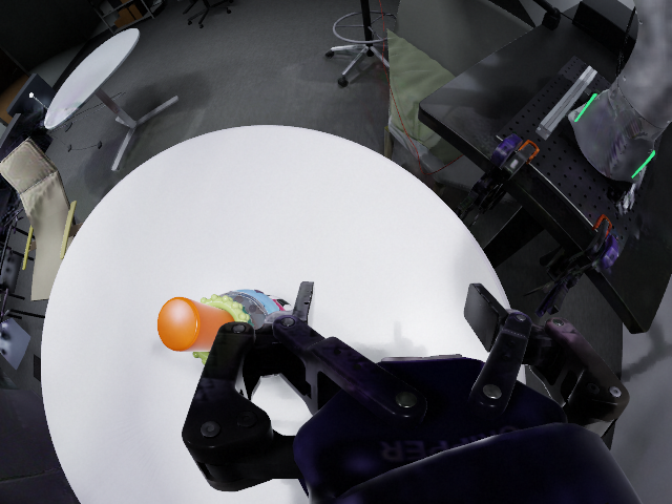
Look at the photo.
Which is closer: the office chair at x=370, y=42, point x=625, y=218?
point x=625, y=218

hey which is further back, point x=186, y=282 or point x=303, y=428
point x=186, y=282

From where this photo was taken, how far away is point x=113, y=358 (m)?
0.395

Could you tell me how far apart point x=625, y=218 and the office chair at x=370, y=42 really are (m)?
1.743

